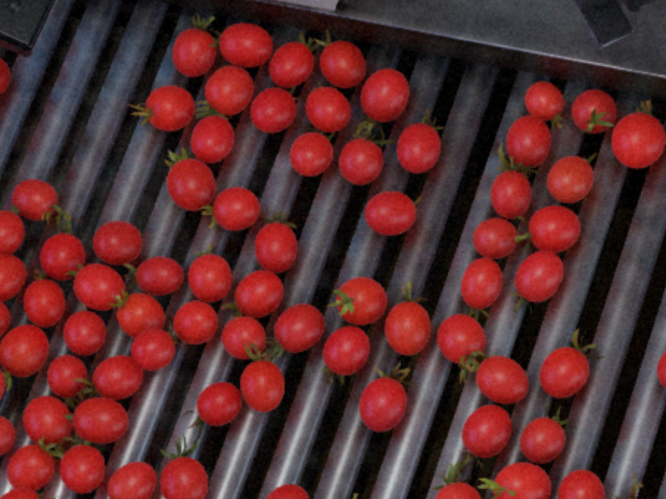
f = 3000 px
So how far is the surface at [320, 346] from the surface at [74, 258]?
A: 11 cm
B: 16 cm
B
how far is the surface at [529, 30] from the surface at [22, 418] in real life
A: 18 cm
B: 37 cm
B
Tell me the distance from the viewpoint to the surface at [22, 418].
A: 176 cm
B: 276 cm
A
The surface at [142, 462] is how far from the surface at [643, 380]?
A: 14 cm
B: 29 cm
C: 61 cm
B
